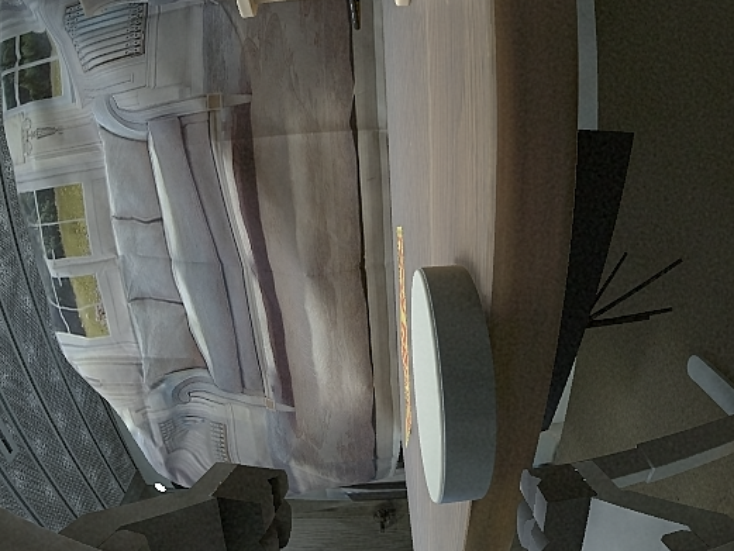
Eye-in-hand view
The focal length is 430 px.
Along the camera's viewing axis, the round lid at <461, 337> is 11.7 centimeters out.
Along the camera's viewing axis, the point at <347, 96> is 66.9 centimeters out.
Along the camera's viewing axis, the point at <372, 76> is 66.8 centimeters out.
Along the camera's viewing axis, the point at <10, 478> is 120.6 centimeters out.
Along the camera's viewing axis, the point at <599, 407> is 159.3 centimeters out.
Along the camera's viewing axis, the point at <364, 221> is 72.8 centimeters out.
